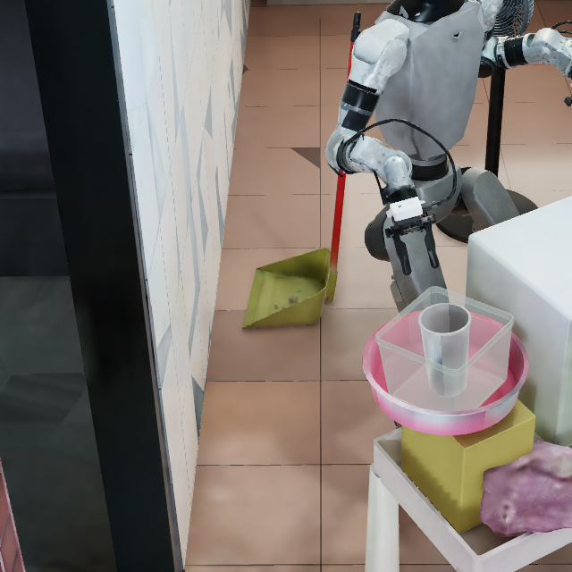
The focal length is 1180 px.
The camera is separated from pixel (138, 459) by 2.26 meters.
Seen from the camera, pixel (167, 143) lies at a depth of 2.33 meters.
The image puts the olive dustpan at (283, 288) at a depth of 3.32 meters.
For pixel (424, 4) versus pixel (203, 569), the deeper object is pixel (203, 569).
